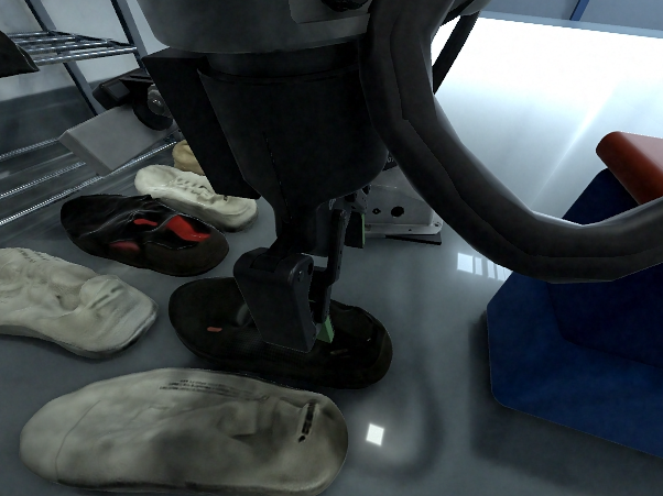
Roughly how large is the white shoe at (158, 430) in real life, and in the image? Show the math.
True size ≈ 27.0 cm
Endpoints: (26, 423), (349, 441)
Size in the image = √((349 - 26)² + (441 - 423)²) = 324 px
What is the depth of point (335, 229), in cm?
14.1
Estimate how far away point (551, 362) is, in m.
0.202
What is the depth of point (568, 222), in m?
0.086
